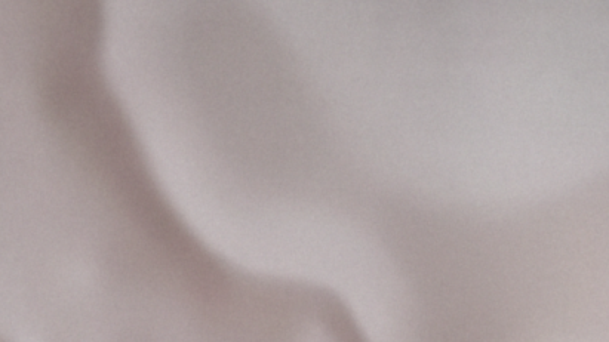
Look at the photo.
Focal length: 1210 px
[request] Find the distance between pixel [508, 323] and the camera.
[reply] around 0.195 m
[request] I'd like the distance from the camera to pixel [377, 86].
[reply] around 0.187 m
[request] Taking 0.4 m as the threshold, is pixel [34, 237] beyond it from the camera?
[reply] no
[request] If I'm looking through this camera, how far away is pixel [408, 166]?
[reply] around 0.189 m
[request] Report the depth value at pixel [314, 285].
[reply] around 0.190 m
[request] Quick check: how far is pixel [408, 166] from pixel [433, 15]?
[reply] around 0.024 m
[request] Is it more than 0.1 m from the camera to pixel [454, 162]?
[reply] yes
